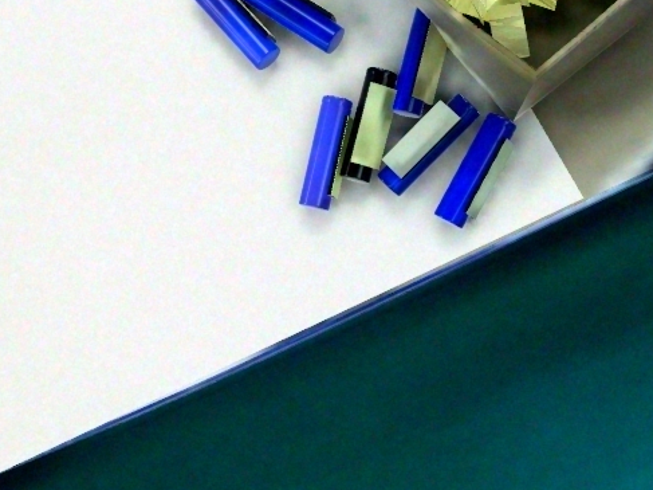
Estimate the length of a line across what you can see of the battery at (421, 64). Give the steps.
Actual size ≈ 2.3 cm
Endpoints: (402, 59), (440, 69)
Size in pixels = √((440 - 402)² + (69 - 59)²) = 39 px
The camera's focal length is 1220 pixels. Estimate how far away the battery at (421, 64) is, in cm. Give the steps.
Distance = focal length × actual size / size in pixels = 1220 × 2.3 / 39 = 71.9 cm
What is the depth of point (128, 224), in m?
0.776
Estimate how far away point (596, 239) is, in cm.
70.5
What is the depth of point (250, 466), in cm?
74.6
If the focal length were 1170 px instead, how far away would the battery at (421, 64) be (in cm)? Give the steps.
Distance = focal length × actual size / size in pixels = 1170 × 2.3 / 39 = 69.0 cm
